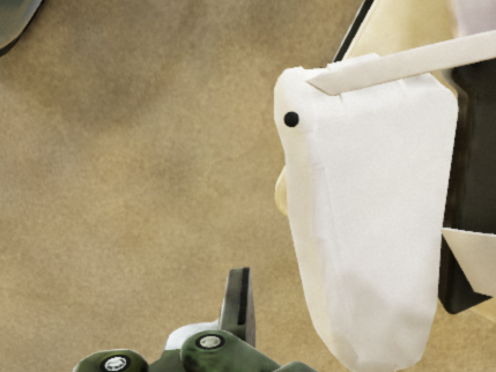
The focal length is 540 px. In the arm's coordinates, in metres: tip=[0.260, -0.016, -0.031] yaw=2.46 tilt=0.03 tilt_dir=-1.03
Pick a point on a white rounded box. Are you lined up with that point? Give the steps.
White rounded box: pixel (390, 246)
Where the gripper would land: (364, 219)
Gap right in the picture ≈ 0.011 m
Gap up in the picture ≈ -0.013 m
Picture right, in the arm's axes = (cos(yaw), sin(yaw)) = (cos(2.46), sin(2.46)) = (-0.777, 0.630)
Picture up, in the arm's axes = (-sin(yaw), cos(yaw)) = (-0.630, -0.777)
Move = gap right × picture right + gap up × picture up = 0.011 × (-0.777, 0.630) + (-0.013) × (-0.630, -0.777) = (0.000, 0.017) m
Goal = tip + move = (0.260, -0.016) + (0.000, 0.017) = (0.260, 0.001) m
Distance to move = √(0.000² + 0.017²) = 0.017 m
Lined up (within 0.02 m)? 0.017 < 0.02, so yes
